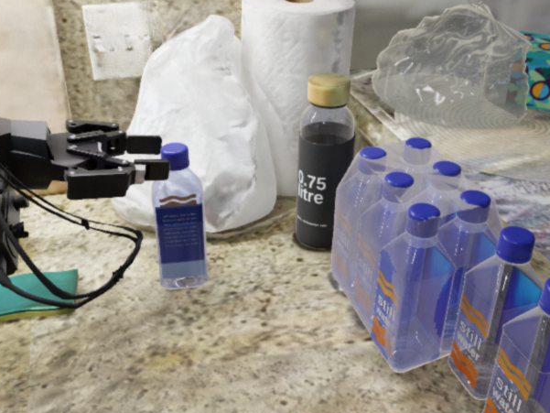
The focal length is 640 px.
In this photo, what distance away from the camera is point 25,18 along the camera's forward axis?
2.925ft

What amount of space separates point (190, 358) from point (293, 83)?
414 millimetres

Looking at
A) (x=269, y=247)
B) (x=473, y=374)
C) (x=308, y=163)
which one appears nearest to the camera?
(x=473, y=374)

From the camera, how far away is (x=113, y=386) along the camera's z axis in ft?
2.150

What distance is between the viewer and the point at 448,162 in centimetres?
69.5

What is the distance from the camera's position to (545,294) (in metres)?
0.509

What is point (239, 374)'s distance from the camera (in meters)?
0.671

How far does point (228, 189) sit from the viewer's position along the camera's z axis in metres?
0.849

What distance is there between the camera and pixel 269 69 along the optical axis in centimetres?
90.5

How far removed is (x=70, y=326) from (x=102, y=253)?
145 mm

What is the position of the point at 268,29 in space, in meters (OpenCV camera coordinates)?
(-0.009, -0.244, 0.881)

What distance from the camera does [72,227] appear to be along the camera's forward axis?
91.2cm

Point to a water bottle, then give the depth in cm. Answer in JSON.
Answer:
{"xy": [188, 245], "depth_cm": 75.7}

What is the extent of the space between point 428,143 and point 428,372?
0.257m

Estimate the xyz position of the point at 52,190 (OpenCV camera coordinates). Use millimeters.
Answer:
(-337, -25, 983)

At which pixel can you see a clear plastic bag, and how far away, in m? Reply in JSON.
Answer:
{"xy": [481, 58], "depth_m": 0.900}

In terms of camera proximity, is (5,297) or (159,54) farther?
(159,54)

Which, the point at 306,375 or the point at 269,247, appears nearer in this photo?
the point at 306,375

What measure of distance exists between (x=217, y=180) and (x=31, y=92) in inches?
12.34
